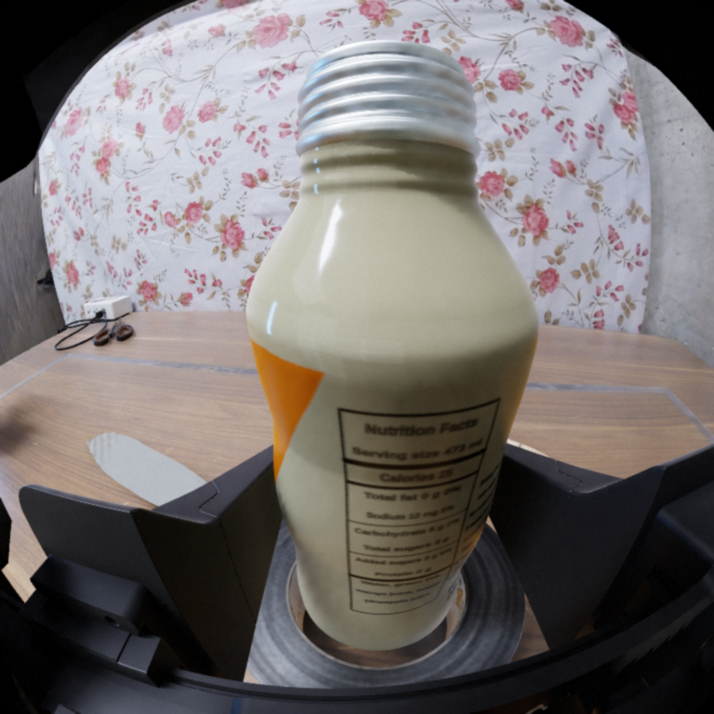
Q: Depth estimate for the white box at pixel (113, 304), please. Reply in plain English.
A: Seen from the camera, the white box at pixel (113, 304) lies at a depth of 679 millimeters.
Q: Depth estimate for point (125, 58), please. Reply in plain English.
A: Seen from the camera, point (125, 58) lies at a depth of 448 millimeters.
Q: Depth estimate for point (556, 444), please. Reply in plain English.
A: Seen from the camera, point (556, 444) lies at a depth of 274 millimeters.
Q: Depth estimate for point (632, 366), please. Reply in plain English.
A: Seen from the camera, point (632, 366) lies at a depth of 412 millimeters.
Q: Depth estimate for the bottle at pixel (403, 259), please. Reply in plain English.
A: Seen from the camera, the bottle at pixel (403, 259) lies at a depth of 46 millimeters.
